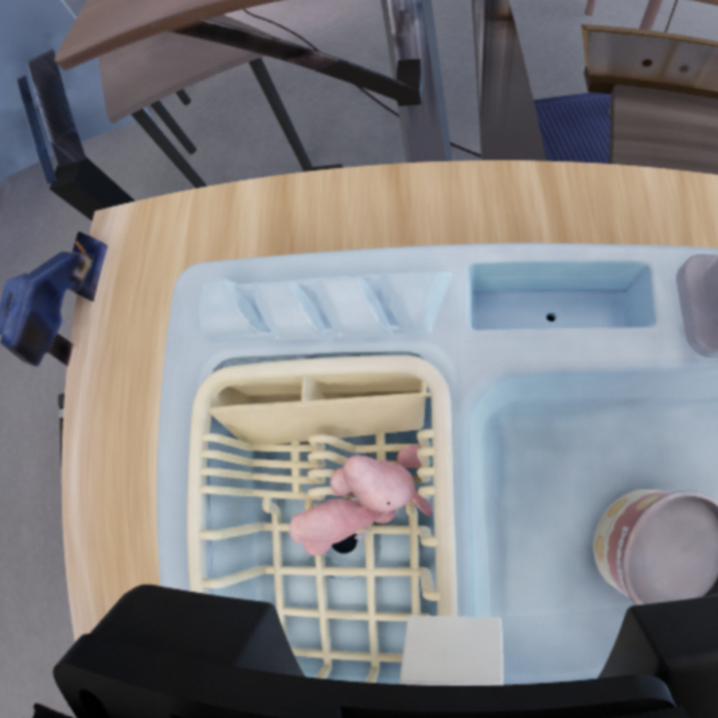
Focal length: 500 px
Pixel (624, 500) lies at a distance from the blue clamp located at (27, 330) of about 414mm.
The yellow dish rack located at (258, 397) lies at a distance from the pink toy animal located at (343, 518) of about 89mm.
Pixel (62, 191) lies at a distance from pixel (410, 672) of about 1009mm.
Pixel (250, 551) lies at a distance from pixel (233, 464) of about 54mm.
